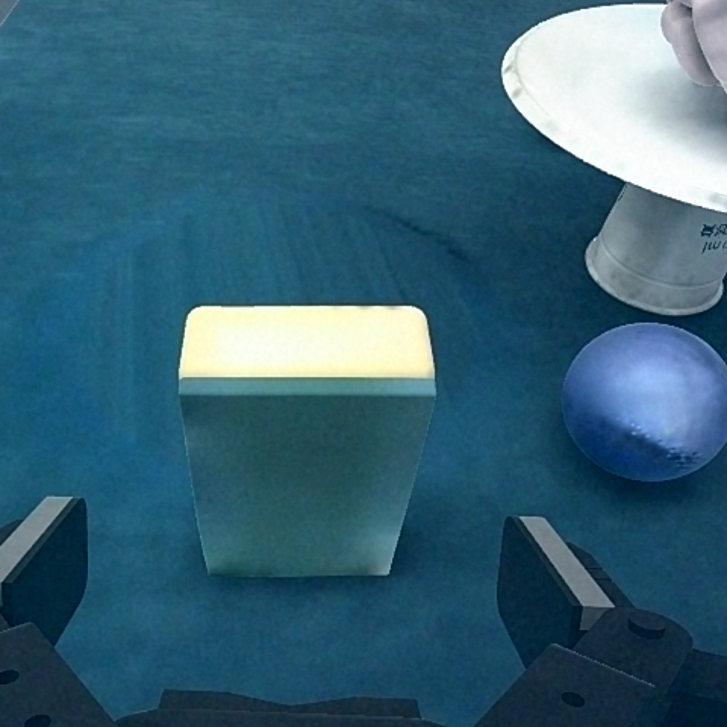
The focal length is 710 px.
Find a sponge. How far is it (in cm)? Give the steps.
Position in the image: (255, 400)
Opposite edges: (184, 441), (423, 441)
Span in the image = 423 − 184 = 239 px
Real span ≈ 6.6 cm
Distance = focal length × real span ÷ span in the image = 710 × 6.6 ÷ 239 = 19.6 cm
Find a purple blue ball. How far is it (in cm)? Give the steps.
Position in the image: (656, 386)
Opposite edges: (649, 322), (649, 481)
Span in the image = 481 − 322 = 159 px
Real span ≈ 6.0 cm
Distance = focal length × real span ÷ span in the image = 710 × 6.0 ÷ 159 = 26.8 cm
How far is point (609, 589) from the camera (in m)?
0.122
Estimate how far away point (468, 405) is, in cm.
32.0
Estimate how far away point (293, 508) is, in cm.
22.3
